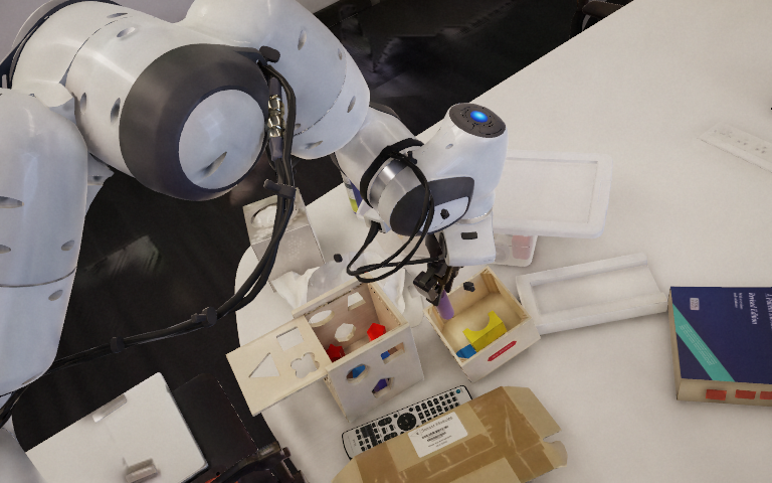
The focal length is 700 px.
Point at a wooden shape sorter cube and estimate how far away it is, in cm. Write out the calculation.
Position in the image: (361, 403)
Edges: (249, 408), (405, 318)
Size in pixels = sqrt((405 - 249)^2 + (408 - 318)^2) = 180 px
Real size ≈ 25.7 cm
Distance = focal length * real size / size in pixels = 700 * 25.7 / 180 = 99.9 cm
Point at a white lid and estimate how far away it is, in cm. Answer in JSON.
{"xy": [617, 277], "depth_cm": 117.8}
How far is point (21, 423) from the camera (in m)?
2.195
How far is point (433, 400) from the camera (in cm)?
106.9
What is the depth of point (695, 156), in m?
1.368
